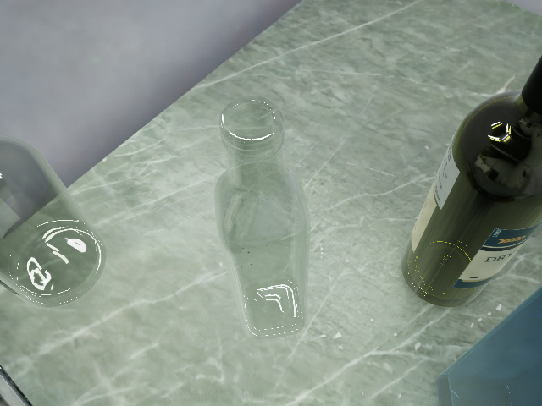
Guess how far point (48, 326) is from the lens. Looks like 45 cm.
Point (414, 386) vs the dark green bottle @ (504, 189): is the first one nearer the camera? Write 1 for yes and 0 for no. 0
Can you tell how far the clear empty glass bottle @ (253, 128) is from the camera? Somewhere near 25 cm.
